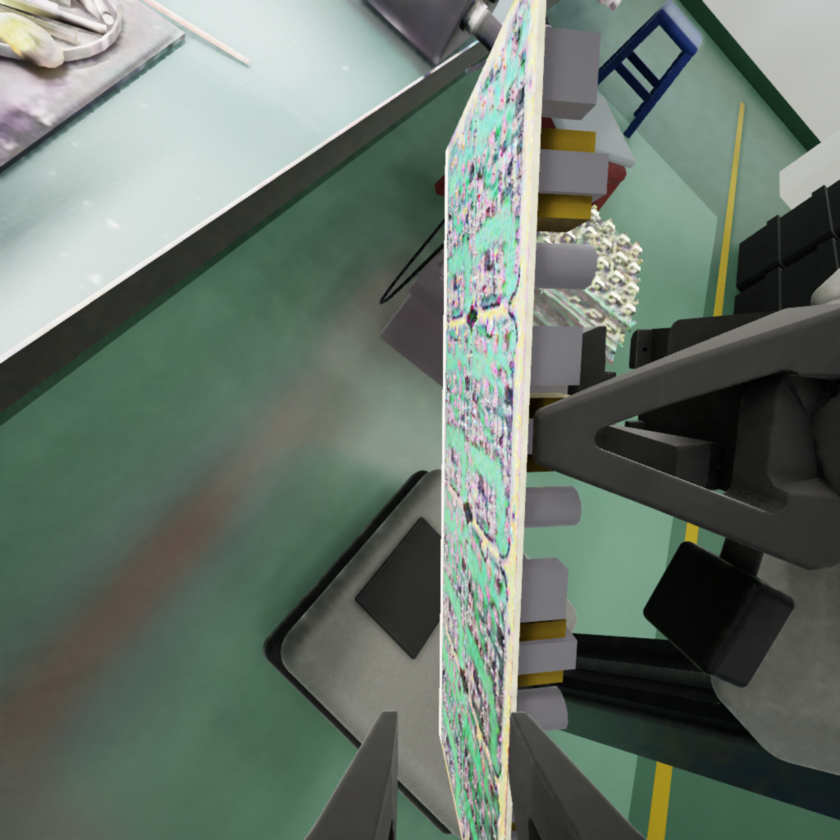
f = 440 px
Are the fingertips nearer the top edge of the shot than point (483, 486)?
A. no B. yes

A

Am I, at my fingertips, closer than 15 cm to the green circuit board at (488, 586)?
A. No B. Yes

B

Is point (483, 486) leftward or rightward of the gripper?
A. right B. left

A

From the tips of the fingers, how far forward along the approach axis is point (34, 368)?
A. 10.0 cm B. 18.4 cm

A

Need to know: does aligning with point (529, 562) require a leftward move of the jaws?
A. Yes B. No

B

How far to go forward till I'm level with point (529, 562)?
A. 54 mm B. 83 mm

A

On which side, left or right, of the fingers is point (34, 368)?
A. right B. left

B

